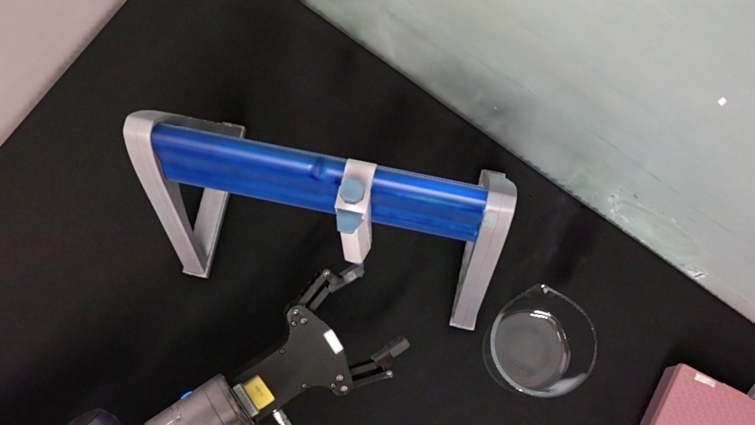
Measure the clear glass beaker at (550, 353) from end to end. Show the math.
Physical size: about 9.4 cm
Edges: (498, 313), (584, 380)
Apparent size = sqrt((584 - 498)^2 + (380 - 313)^2) = 109 px
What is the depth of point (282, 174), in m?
0.660
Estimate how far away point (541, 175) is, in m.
0.922
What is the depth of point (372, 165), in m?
0.650
